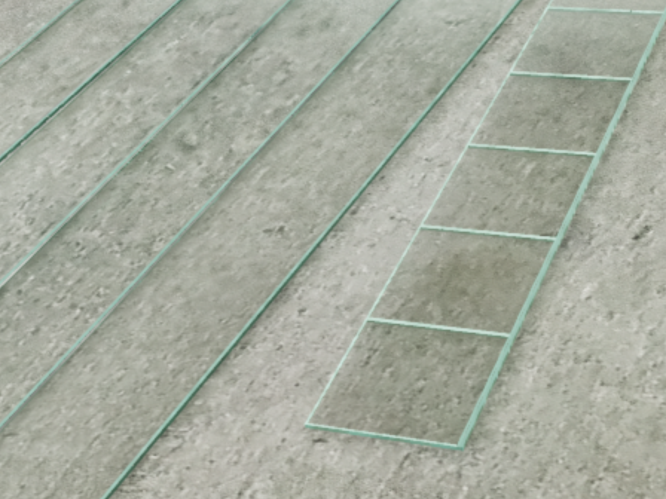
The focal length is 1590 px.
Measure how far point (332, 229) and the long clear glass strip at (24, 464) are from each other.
About 273 millimetres
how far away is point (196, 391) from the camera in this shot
About 986 millimetres
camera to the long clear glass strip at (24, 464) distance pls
About 958 millimetres
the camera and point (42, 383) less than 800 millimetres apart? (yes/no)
No
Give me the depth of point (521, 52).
About 1241 millimetres
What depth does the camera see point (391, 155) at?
About 1159 millimetres
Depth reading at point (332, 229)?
About 1100 millimetres
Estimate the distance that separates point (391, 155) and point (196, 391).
About 265 millimetres
